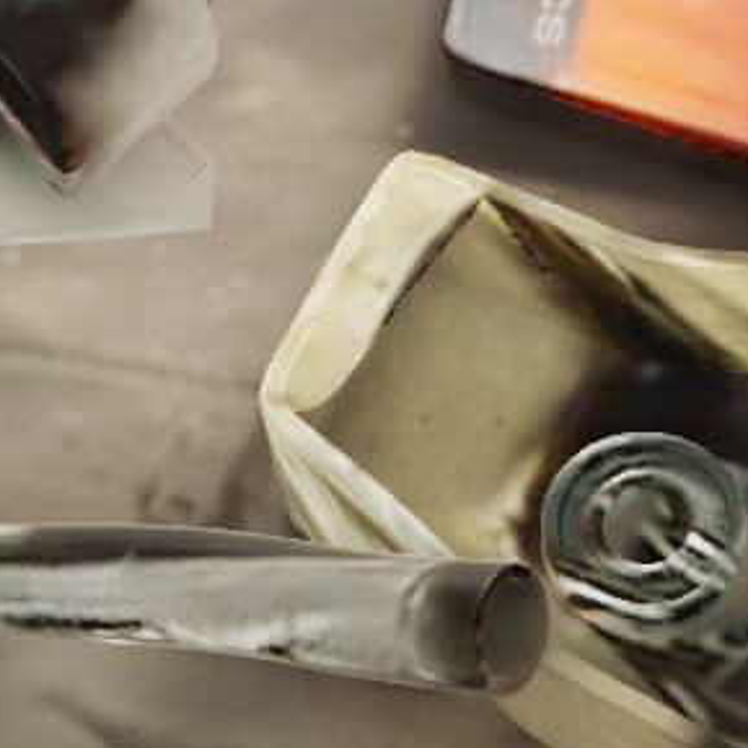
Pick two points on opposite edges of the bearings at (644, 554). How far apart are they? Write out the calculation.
True span ≈ 4.7 cm
Opposite edges: (644, 432), (644, 638)
Span in pixels = 638 - 432 = 206 px
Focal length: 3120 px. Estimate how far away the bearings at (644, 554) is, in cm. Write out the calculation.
Depth = focal length × true span / span in pixels = 3120 × 4.7 / 206 = 71.2 cm
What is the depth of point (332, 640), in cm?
59.8
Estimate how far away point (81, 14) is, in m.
0.41
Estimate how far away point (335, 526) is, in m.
0.67
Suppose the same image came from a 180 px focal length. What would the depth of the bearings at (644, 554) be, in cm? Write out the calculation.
Depth = focal length × true span / span in pixels = 180 × 4.7 / 206 = 4.1 cm
